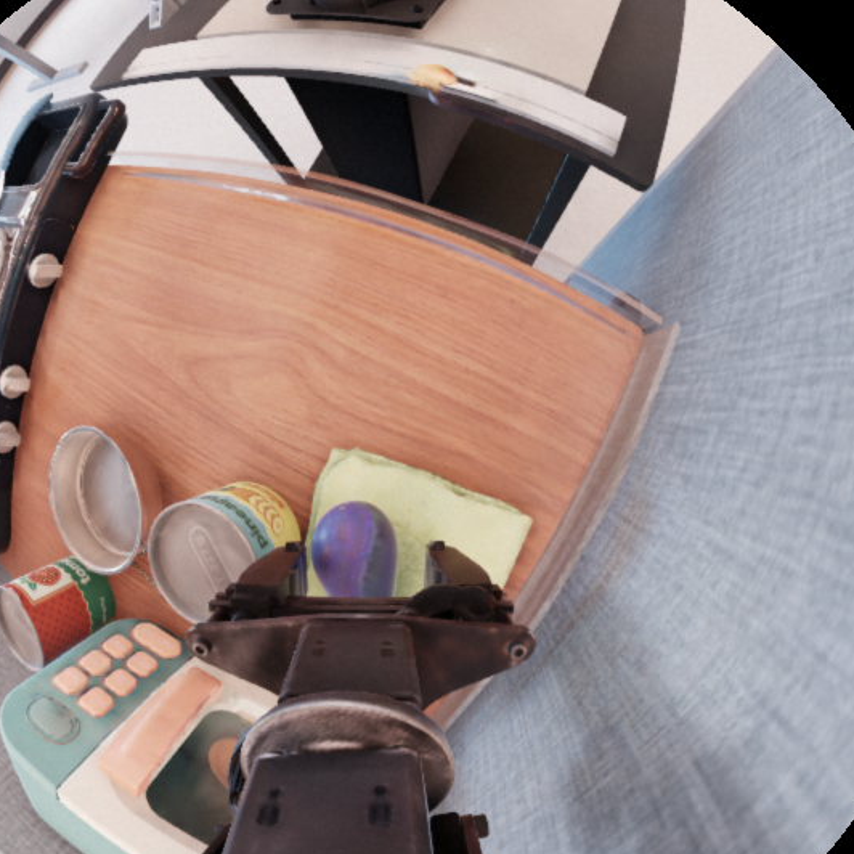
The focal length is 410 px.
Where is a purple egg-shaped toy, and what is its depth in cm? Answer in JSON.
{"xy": [363, 533], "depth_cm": 16.8}
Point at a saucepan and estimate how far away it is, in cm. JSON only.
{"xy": [113, 477], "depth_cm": 24.0}
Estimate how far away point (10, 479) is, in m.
0.259
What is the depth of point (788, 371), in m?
0.077
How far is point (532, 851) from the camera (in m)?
0.088
